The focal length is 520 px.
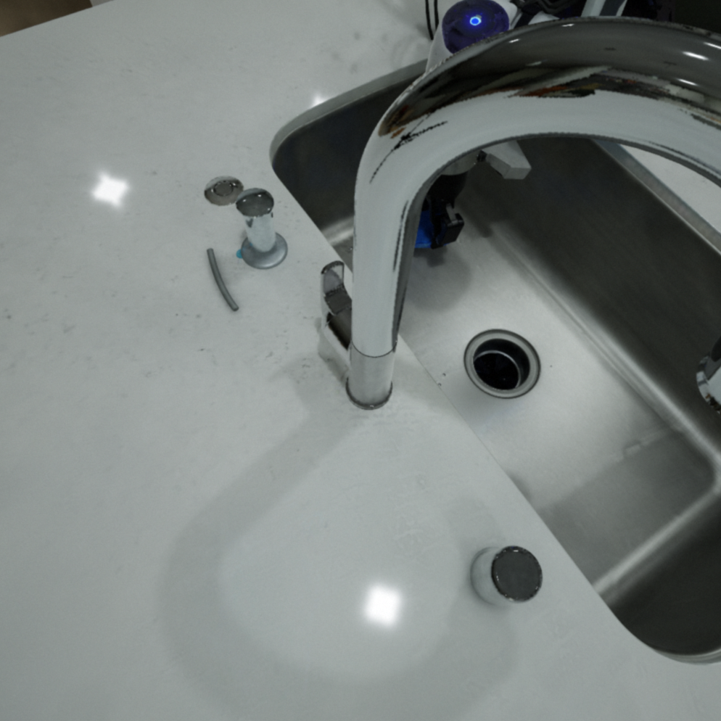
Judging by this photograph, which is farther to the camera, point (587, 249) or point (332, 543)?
point (587, 249)

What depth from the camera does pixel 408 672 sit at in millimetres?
427

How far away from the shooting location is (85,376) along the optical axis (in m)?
0.527

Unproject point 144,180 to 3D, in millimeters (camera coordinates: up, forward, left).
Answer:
(219, 638, 262)

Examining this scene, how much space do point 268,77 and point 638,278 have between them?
23.49 inches

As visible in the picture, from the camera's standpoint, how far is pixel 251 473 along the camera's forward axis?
1.613 feet

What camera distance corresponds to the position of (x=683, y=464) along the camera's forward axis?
753 mm

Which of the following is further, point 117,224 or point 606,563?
point 606,563

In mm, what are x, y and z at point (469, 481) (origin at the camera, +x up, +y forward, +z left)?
(-114, 495, -103)

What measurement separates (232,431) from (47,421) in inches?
7.02

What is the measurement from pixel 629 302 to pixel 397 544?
55.5 centimetres

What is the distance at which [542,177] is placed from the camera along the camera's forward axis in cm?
82.2

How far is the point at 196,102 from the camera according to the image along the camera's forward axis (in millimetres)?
697

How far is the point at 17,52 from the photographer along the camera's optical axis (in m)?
0.727

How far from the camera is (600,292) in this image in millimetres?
830

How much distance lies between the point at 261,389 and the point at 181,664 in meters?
0.244

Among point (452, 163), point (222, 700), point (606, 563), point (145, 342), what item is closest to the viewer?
point (452, 163)
